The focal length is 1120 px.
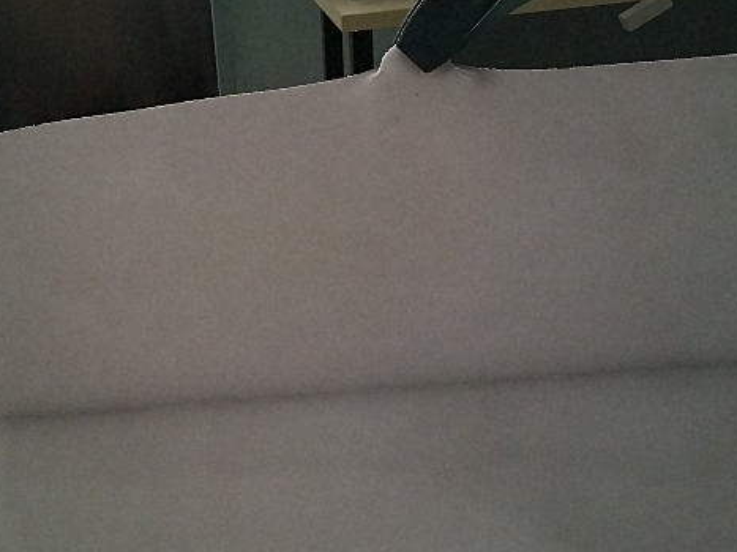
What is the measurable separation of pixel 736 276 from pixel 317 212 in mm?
223

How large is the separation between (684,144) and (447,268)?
13.5 cm

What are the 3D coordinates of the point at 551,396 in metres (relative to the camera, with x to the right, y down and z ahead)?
(0.096, 0.064, 0.599)

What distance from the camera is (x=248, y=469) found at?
0.572 meters

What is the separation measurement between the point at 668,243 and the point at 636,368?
0.070 metres

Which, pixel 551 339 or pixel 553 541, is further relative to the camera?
pixel 551 339

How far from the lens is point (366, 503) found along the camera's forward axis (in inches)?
22.27

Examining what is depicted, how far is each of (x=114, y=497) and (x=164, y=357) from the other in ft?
0.248

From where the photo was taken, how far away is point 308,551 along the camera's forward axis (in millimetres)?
552

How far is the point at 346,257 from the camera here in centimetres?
57.4

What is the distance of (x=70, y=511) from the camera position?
556 mm

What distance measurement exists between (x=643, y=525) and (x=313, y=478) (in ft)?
0.542

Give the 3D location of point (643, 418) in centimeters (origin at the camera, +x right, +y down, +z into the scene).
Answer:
(14.3, 7.4, 59.5)

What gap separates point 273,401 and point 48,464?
0.121m

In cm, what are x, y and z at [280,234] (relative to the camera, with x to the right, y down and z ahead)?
(-4.5, -2.1, 56.6)

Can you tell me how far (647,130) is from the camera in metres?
0.571

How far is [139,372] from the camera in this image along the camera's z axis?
1.903 ft

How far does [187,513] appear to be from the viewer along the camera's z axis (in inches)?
21.99

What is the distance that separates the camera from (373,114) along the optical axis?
549mm

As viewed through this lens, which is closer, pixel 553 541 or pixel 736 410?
pixel 553 541
